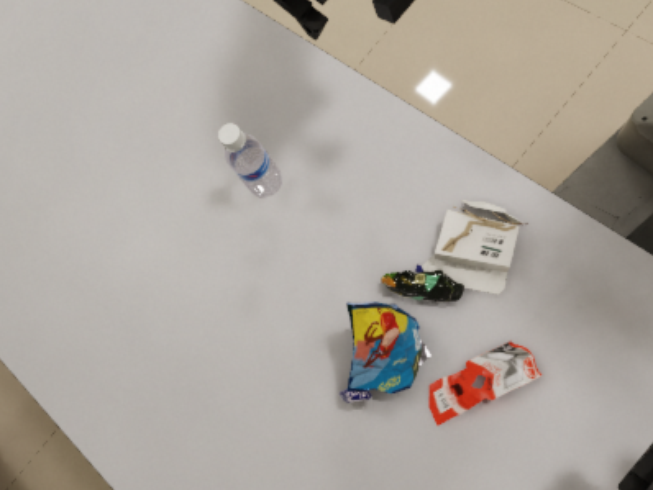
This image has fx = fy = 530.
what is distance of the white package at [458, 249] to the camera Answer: about 29 inches
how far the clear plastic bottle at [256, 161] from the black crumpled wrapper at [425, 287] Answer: about 12 inches
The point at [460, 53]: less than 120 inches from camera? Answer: yes
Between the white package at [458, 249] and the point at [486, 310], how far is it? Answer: about 4 inches
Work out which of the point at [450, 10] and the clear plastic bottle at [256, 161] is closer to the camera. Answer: the clear plastic bottle at [256, 161]
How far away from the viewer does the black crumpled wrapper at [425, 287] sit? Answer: about 29 inches
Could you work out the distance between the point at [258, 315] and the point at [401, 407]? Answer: about 10 inches
